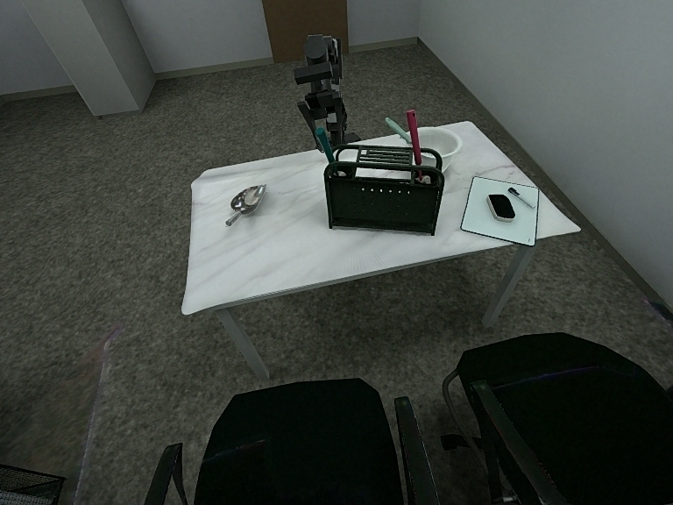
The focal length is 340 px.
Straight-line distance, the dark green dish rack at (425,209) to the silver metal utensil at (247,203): 0.7m.
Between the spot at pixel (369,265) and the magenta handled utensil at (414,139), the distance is 0.4m.
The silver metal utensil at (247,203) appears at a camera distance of 1.3m.
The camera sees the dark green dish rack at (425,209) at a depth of 1.0m.
